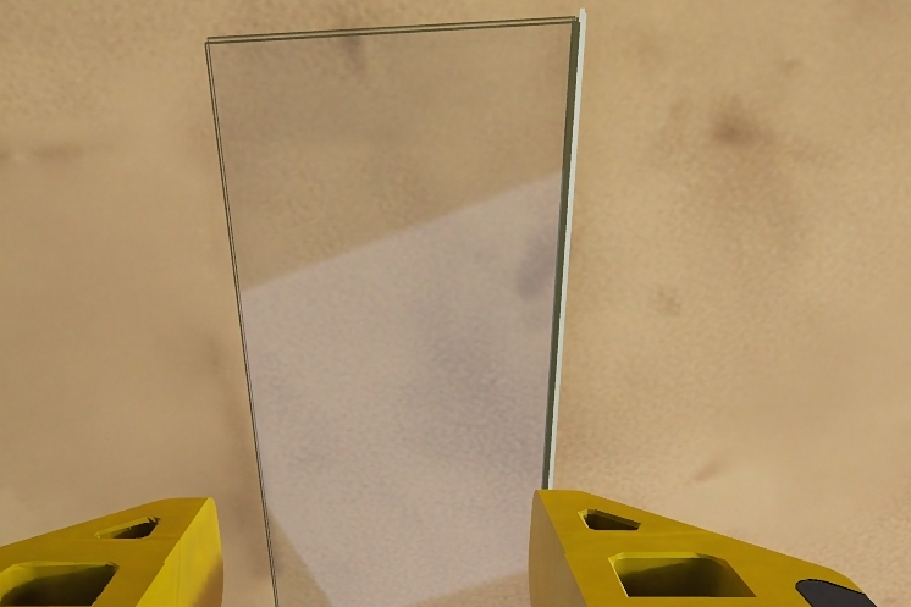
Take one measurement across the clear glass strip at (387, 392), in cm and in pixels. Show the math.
True size ≈ 5.5 cm
Endpoints: (250, 403), (560, 380)
Size in the image = √((560 - 250)² + (403 - 380)²) = 311 px
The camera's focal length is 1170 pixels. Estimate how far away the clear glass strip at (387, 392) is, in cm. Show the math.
Distance from the camera = focal length × true size / size in the image = 1170 × 5.5 / 311 = 20.7 cm
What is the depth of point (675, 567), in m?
0.113
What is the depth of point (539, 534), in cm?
13.0
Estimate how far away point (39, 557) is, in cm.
11.3
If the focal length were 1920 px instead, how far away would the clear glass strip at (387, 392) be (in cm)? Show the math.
Distance from the camera = focal length × true size / size in the image = 1920 × 5.5 / 311 = 34.0 cm
